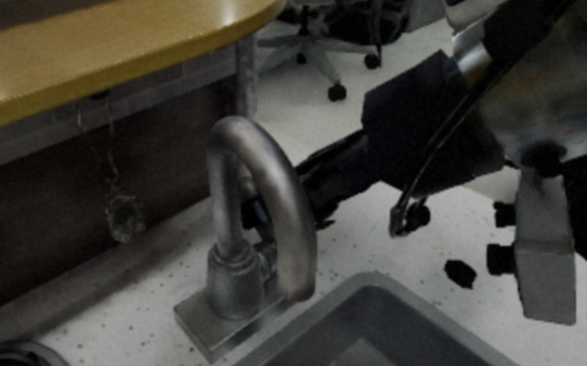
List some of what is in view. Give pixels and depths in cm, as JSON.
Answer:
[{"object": "tap spout", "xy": [230, 132], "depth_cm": 21.4}]

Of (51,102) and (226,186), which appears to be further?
(226,186)

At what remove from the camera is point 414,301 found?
0.381 meters

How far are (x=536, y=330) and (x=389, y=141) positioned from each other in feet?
0.728

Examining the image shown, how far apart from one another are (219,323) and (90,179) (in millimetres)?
163

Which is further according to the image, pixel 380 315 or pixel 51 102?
pixel 380 315

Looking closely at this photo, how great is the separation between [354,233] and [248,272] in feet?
0.536

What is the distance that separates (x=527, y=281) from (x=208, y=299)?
204 millimetres

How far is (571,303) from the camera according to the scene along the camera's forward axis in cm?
22.6

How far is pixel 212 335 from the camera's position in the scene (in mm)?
316

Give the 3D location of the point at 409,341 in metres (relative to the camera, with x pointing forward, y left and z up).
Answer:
(0.389, -0.088, -0.133)

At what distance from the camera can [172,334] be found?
0.332 meters

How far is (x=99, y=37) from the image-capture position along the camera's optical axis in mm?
173

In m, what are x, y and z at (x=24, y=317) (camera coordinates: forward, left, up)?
(0.325, 0.233, -0.117)

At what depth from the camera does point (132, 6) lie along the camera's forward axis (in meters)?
0.211

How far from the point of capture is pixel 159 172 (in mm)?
397

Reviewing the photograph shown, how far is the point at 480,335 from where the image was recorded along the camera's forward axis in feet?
1.200
